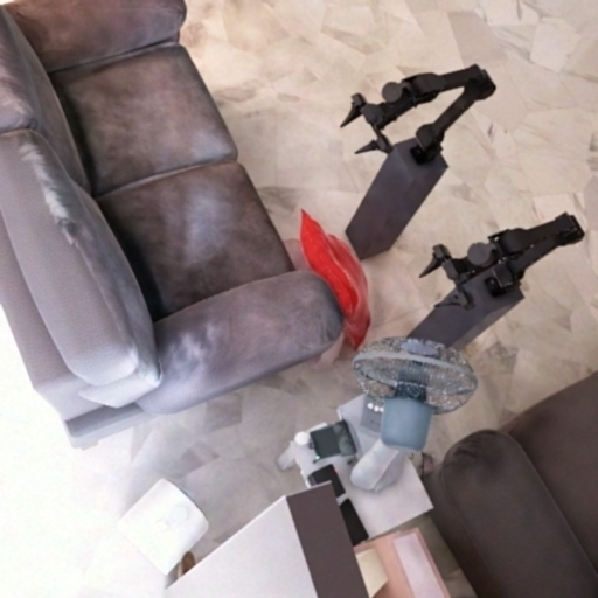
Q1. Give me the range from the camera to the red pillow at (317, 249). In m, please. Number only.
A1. 2.60

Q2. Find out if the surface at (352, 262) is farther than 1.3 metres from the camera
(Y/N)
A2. Y.

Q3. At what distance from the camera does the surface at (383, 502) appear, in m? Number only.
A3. 2.52

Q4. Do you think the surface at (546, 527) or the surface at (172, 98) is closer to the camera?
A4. surface at (546, 527)

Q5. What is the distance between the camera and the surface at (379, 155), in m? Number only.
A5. 3.39

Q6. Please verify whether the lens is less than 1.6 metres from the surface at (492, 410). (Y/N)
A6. N.

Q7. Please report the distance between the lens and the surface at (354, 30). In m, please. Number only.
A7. 3.62

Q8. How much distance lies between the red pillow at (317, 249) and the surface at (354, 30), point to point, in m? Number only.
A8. 1.47

